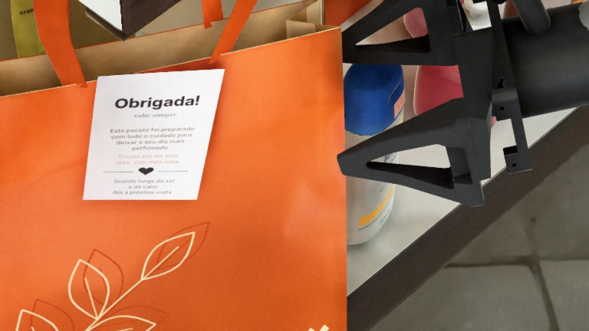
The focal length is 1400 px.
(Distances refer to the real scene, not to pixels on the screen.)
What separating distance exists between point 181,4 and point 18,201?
0.254 metres

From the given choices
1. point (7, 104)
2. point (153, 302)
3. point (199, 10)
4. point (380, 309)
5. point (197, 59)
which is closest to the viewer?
point (7, 104)

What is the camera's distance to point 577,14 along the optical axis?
0.754 metres

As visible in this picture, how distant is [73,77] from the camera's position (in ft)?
2.353

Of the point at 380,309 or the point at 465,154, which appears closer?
the point at 465,154

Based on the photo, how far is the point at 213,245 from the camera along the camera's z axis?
81.0 cm

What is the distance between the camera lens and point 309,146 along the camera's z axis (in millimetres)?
790

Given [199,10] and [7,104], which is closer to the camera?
[7,104]

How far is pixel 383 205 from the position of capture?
936 mm

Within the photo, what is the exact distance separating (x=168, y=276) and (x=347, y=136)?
148 millimetres

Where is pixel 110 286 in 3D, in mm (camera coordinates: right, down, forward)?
(-106, 70, 804)

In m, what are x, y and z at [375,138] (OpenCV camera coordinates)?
(0.043, -0.015, 0.747)

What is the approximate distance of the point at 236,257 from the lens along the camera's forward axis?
2.693 feet

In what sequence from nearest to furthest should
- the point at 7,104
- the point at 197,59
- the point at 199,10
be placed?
the point at 7,104 < the point at 197,59 < the point at 199,10

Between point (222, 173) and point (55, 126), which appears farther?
point (222, 173)

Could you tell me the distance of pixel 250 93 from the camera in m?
0.757

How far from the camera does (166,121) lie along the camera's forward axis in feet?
2.440

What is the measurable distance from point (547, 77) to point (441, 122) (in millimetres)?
71

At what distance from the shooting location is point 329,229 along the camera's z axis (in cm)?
83.0

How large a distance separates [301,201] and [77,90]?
0.158 meters

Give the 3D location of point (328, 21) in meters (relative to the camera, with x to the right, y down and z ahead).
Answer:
(0.027, -0.112, 1.087)

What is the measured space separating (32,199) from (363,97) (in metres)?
0.217

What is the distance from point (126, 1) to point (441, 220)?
424mm
